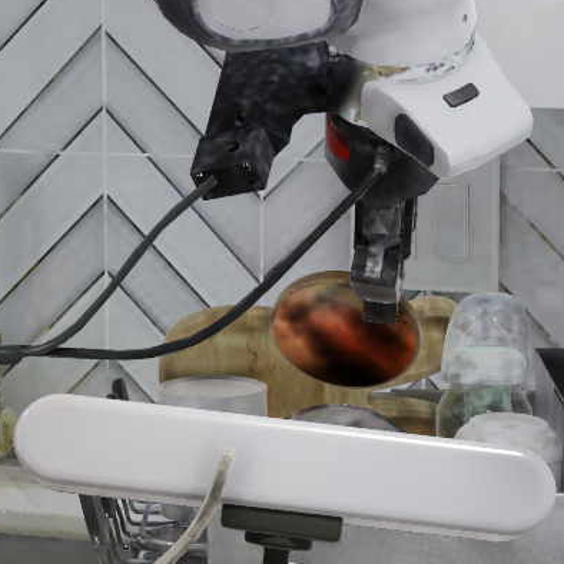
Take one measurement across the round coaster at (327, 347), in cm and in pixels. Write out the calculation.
Real span ≈ 9.8 cm
Opposite edges: (274, 300), (413, 362)
Span in the image = √((413 − 274)² + (362 − 300)²) = 152 px
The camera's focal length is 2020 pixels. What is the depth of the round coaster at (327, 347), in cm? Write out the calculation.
Distance = focal length × real span / span in the image = 2020 × 9.8 / 152 = 130.2 cm
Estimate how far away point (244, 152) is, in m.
1.093
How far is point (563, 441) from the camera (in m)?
1.428
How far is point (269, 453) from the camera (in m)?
0.643
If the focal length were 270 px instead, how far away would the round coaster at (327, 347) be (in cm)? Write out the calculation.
Distance = focal length × real span / span in the image = 270 × 9.8 / 152 = 17.4 cm
